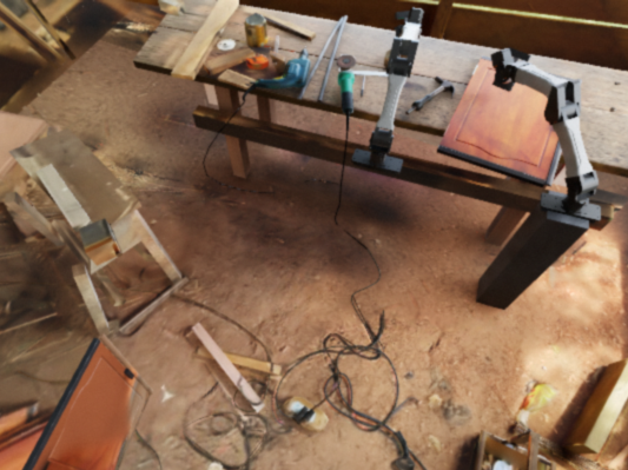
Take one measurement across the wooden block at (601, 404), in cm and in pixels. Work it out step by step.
Physical size ≈ 13.2 cm
Edge pixels: (589, 398), (618, 414)
Size in the image = √((618 - 589)² + (414 - 398)²) = 33 px
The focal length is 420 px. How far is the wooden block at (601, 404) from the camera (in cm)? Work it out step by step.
Distance = focal length × physical size / size in the image = 420 × 13.2 / 33 = 168.0 cm
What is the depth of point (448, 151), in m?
1.711
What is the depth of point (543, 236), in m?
1.621
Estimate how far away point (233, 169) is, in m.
2.687
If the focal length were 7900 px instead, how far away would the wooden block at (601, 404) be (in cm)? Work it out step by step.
Distance = focal length × physical size / size in the image = 7900 × 13.2 / 33 = 3160.0 cm
